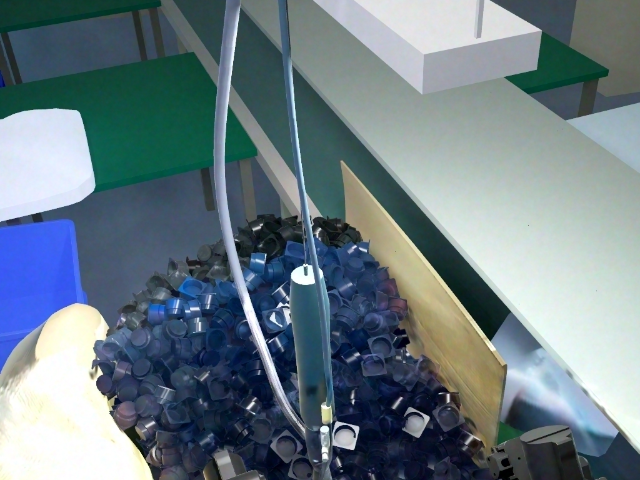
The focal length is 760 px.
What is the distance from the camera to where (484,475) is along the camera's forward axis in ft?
4.30

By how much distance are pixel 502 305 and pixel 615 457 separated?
45.4 cm

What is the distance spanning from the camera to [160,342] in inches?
55.73

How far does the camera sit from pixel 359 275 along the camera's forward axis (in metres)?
1.51

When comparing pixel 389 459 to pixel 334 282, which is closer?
pixel 389 459

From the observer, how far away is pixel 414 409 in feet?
4.45

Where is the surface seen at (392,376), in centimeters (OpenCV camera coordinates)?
(13.6, 25.5, 141.1)

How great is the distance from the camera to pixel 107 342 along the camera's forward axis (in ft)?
4.76

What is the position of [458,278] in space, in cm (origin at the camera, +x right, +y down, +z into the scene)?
(34.1, 9.5, 186.5)

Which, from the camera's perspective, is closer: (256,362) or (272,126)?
(256,362)

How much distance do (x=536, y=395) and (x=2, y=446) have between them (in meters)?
0.97

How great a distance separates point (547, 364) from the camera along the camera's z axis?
1.50 metres

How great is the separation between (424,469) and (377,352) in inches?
8.84

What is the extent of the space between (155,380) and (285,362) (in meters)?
0.24

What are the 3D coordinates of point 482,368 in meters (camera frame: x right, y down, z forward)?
(0.265, 0.209, 1.234)

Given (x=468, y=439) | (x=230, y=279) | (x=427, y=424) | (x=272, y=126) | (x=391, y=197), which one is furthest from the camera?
(x=272, y=126)

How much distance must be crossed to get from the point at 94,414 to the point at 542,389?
0.84 m

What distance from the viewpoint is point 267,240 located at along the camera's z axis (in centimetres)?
151.1

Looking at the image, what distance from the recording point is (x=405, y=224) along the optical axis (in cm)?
205.7

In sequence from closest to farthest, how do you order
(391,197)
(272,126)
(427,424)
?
(427,424), (391,197), (272,126)

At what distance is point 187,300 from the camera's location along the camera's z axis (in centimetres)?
147.7

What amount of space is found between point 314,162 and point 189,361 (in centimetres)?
107.0
